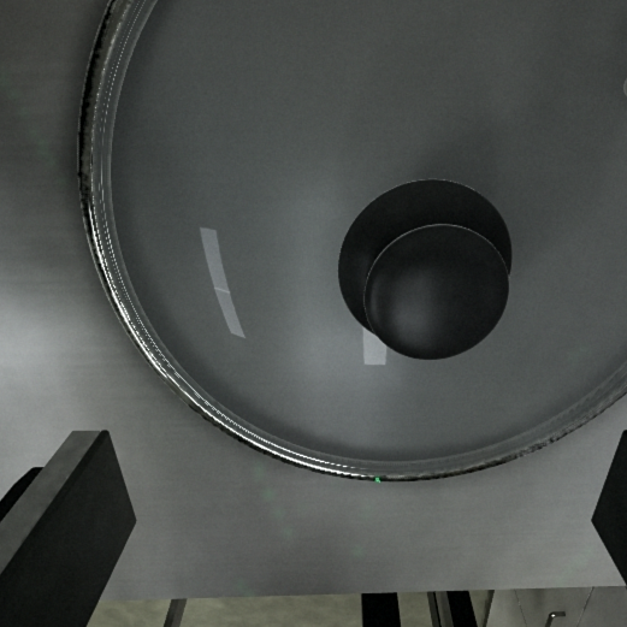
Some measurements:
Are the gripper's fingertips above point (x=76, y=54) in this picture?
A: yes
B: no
B
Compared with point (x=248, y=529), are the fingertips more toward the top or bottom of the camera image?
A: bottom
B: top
B
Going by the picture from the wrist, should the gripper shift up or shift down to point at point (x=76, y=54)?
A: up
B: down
A
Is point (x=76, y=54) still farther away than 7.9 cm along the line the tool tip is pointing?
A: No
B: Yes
B
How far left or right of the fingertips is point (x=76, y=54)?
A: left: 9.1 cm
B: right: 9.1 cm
A
